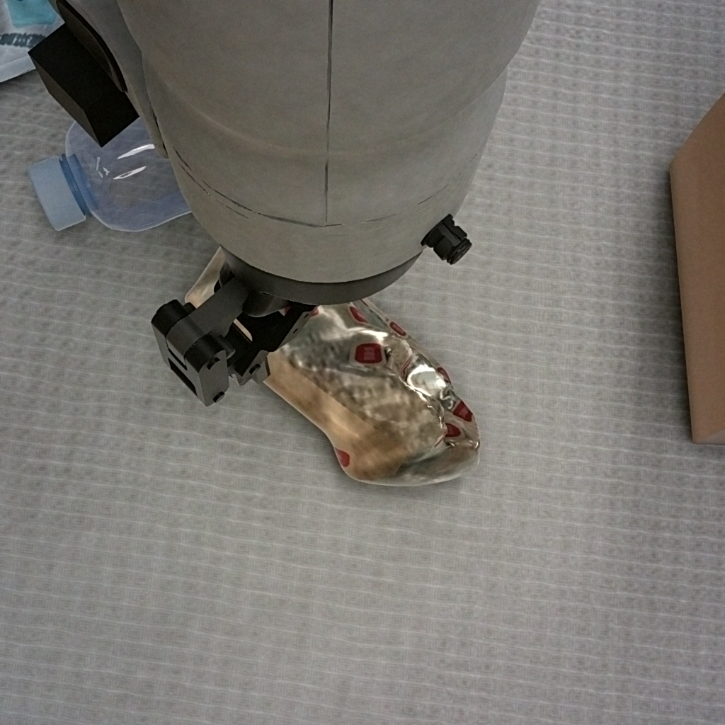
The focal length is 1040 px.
Q: Give me the depth of the spot at (377, 406).
A: 476 mm
Q: What's the distance between the spot at (552, 316) and the spot at (566, 50)?
A: 156 mm
Q: Judging from the image, how far is the spot at (488, 529) from the spot at (312, 370)?
A: 126 mm
